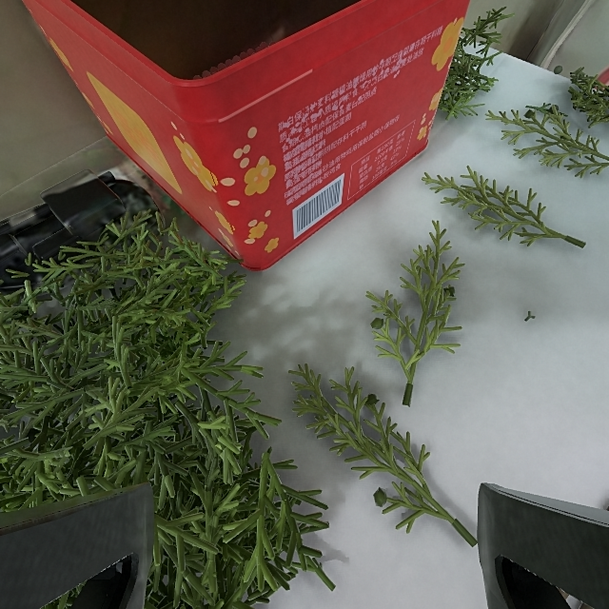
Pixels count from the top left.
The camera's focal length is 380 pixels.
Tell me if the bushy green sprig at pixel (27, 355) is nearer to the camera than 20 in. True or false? true
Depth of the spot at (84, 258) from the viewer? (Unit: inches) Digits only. 8.7
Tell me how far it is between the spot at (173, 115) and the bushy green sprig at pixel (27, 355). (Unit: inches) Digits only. 4.9
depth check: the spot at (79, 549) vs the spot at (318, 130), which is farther spot at (318, 130)
